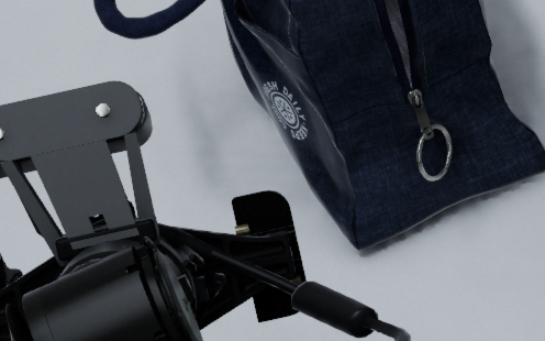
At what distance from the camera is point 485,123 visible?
1647 millimetres

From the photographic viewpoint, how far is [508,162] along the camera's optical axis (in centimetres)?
166.9

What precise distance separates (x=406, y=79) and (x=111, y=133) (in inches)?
15.82

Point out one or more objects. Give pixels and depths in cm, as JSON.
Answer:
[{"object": "dark blue bag", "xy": [351, 12], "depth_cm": 157.9}]

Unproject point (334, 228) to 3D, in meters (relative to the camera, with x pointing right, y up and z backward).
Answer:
(0.036, -0.033, -1.707)

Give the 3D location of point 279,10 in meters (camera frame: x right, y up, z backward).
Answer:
(0.004, 0.087, -1.623)

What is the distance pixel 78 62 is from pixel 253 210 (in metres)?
0.616

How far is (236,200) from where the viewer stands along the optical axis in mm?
1304

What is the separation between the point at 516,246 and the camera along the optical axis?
1648mm

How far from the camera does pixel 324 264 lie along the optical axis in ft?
5.534

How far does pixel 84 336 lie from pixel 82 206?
0.408 ft

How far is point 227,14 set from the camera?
1678 mm

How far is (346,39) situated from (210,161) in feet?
0.737

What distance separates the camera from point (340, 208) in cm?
167.4

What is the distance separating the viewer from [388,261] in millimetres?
1672
